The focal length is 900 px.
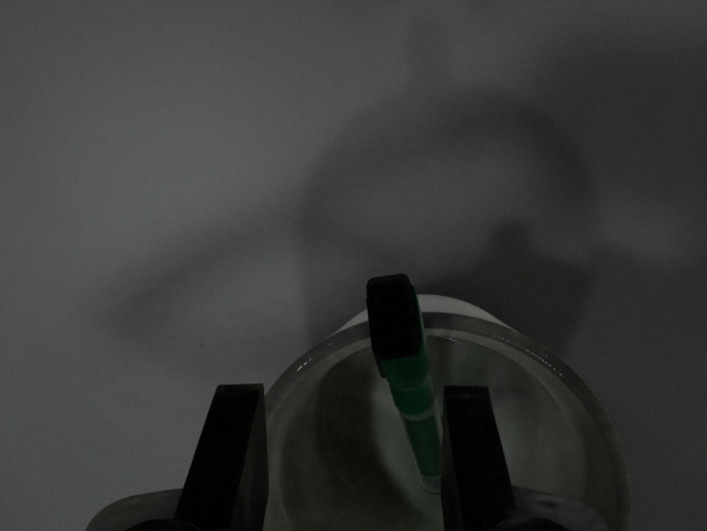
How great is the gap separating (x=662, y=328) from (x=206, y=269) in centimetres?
15.1

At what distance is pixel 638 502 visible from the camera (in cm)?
30.2

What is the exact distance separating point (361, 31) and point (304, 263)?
7.7 cm

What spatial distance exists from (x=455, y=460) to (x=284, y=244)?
0.182m

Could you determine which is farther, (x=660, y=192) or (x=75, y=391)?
(x=75, y=391)

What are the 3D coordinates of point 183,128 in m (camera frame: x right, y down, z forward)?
(-0.056, -0.045, 0.297)

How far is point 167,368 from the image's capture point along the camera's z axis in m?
0.307

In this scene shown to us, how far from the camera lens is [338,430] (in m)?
0.295

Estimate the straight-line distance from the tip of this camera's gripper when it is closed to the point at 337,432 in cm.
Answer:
14.8

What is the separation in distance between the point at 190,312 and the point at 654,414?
0.158 meters

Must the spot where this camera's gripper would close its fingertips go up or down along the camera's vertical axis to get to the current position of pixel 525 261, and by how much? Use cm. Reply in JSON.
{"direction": "up", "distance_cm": 2.9}

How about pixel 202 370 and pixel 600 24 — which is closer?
pixel 600 24

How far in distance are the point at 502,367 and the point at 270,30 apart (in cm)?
13.1

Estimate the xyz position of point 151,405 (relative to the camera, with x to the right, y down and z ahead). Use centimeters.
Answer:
(-6.9, 4.7, 30.9)

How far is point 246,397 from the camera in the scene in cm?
14.0

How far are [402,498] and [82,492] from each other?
4.38 inches

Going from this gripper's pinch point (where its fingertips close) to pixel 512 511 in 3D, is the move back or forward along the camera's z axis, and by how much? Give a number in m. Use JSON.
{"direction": "back", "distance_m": 0.036}

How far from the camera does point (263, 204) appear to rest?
0.977 feet

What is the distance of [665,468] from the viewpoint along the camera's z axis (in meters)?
0.300

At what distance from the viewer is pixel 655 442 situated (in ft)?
0.980

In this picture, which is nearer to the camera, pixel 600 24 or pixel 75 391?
pixel 600 24

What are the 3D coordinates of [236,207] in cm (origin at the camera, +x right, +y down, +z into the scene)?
(-3.9, -1.9, 29.9)

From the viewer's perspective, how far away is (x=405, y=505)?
0.295 m

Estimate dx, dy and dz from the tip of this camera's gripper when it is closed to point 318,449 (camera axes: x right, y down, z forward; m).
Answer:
(-0.011, 0.030, 0.138)

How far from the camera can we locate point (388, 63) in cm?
29.0
